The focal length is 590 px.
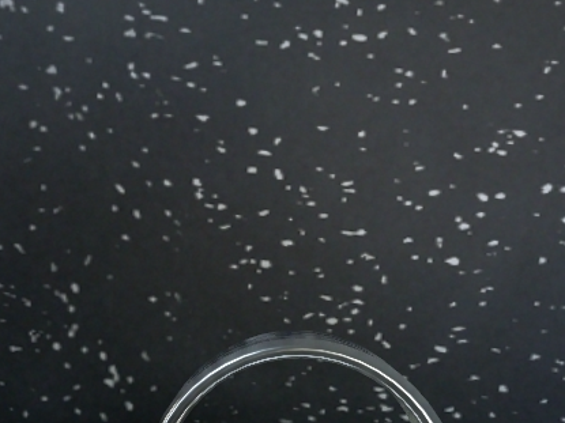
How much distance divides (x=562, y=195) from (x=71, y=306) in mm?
233

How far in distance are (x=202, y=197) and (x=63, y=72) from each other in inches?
3.34

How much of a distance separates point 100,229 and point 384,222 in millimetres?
133

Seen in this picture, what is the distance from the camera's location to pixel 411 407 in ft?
0.348

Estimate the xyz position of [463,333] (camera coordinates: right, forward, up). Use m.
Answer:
(0.084, 0.278, -0.057)

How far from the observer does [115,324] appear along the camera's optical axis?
283 millimetres

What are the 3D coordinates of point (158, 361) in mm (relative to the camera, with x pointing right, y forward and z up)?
(-60, 285, -73)

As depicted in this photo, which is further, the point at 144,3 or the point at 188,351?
the point at 188,351

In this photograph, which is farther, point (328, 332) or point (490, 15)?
point (328, 332)

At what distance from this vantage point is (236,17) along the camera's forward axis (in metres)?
0.262

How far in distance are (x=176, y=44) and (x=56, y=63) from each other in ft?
0.183

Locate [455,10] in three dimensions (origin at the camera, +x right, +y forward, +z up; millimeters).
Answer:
(74, 258, 87)

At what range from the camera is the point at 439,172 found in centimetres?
26.8

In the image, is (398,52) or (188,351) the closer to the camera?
(398,52)

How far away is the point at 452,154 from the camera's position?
26.7 centimetres

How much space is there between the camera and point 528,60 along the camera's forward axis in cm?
26.0

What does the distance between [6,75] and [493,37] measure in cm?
21.8

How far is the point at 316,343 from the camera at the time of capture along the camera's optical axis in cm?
10.7

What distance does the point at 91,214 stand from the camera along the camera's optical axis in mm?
276

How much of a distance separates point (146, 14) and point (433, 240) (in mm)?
164

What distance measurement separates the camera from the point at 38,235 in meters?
0.279
